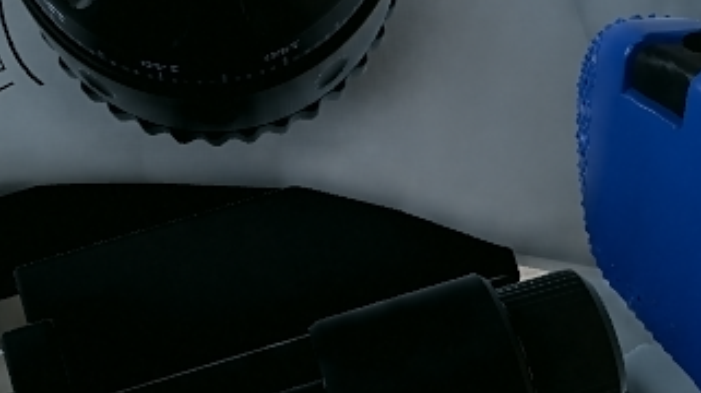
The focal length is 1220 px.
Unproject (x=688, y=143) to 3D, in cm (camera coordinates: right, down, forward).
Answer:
(2.7, -0.4, 9.8)

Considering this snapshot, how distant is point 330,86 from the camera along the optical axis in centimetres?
17.1

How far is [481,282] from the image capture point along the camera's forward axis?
0.156m

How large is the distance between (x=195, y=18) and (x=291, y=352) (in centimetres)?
7.1

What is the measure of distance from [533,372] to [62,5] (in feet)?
0.235

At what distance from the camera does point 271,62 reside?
0.145 metres

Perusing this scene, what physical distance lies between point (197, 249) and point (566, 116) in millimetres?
64

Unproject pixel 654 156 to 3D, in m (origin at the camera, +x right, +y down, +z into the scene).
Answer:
(0.026, -0.003, 0.103)

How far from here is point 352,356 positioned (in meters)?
0.150

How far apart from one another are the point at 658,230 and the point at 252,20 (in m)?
0.053

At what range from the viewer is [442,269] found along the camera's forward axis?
0.201m

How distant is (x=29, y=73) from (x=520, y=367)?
9.4cm

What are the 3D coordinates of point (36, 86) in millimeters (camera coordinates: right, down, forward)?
(-50, -18, 195)

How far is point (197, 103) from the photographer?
0.151 m

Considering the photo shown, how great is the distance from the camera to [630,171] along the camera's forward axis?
10.7 cm

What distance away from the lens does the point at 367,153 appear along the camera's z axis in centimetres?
19.7

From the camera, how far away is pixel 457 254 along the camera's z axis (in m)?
0.202

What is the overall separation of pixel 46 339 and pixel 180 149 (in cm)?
3.7
